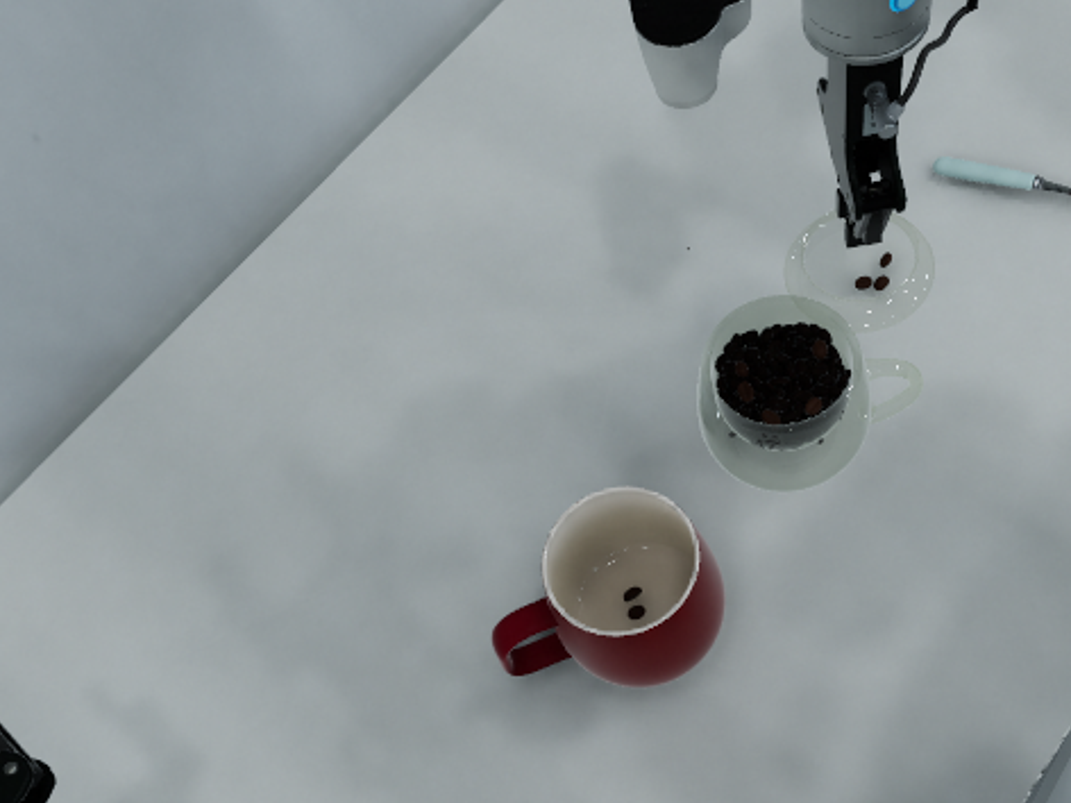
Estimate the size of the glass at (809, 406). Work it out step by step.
True size ≈ 10.4 cm
Endpoints: (722, 320), (857, 454)
Apparent size = √((857 - 722)² + (454 - 320)²) = 190 px
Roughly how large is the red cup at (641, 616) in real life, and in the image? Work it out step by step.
True size ≈ 9.9 cm
Endpoints: (542, 559), (707, 655)
Apparent size = √((707 - 542)² + (655 - 559)²) = 191 px
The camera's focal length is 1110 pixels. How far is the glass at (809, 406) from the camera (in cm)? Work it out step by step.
Depth = focal length × true size / apparent size = 1110 × 10.4 / 190 = 60.8 cm
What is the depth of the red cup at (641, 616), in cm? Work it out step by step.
Depth = focal length × true size / apparent size = 1110 × 9.9 / 191 = 57.5 cm
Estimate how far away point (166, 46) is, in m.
0.650
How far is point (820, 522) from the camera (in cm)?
62.4
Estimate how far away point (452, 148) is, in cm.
77.6
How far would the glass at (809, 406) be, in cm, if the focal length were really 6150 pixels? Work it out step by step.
Depth = focal length × true size / apparent size = 6150 × 10.4 / 190 = 336.6 cm
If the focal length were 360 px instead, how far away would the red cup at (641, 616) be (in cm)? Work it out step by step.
Depth = focal length × true size / apparent size = 360 × 9.9 / 191 = 18.7 cm
